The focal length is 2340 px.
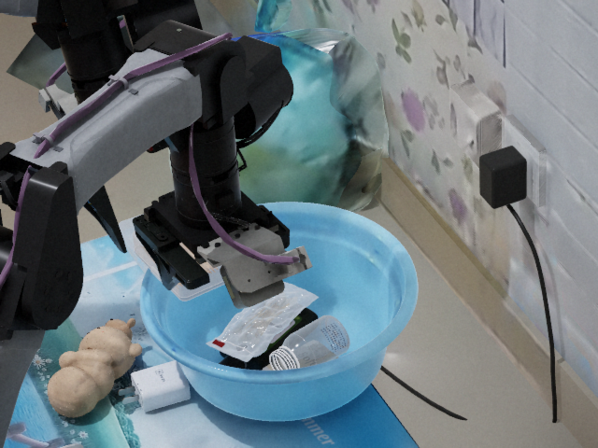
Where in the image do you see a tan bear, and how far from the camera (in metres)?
(109, 342), 2.214 metres

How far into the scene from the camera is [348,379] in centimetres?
213.8

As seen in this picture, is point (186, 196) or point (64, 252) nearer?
point (64, 252)

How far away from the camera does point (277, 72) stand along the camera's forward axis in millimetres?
2027

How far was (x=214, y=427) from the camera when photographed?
2.17m

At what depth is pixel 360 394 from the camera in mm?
2200

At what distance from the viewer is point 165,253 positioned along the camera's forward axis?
80.14 inches

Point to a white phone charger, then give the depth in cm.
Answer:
(161, 387), 218.8 cm

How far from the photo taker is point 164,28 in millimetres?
1941

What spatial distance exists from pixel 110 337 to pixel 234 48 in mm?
403

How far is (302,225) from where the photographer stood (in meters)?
2.28

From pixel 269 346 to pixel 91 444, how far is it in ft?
0.64

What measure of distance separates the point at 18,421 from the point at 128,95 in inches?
18.15

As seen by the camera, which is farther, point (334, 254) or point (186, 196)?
point (334, 254)

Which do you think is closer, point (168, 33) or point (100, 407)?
point (168, 33)

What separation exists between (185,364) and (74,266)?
320 millimetres

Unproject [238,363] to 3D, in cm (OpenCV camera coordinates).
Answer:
(-5.7, 13.2, 221.2)

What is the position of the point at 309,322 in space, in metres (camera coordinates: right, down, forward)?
(0.010, 0.095, 2.249)

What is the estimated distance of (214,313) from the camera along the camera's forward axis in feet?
7.49
